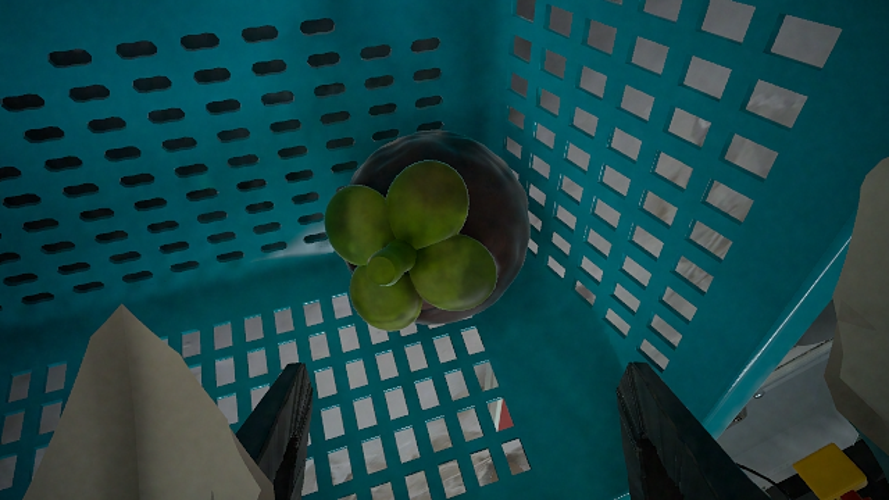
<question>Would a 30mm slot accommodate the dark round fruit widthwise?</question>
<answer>no</answer>
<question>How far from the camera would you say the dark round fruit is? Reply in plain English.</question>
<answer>Approximately 115mm.</answer>
